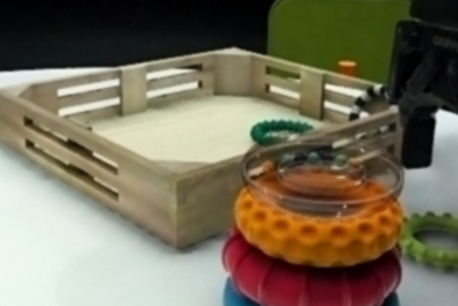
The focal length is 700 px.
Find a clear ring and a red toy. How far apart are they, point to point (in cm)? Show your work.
Clear ring: at (275, 171), depth: about 34.0 cm
Red toy: at (322, 293), depth: about 33.4 cm
Offset across the image: about 6.1 cm
Depth offset = 34.0 - 33.4 = 0.6 cm
Total distance = sqrt(offset across the image^2 + depth offset^2) = sqrt(6.1^2 + 0.6^2) = 6.1 cm
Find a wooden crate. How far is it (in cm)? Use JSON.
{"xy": [175, 170], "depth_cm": 46.4}
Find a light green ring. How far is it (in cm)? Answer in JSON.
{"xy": [449, 258], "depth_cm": 44.9}
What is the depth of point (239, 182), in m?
0.487
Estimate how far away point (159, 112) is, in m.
0.756
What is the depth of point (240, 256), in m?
0.355
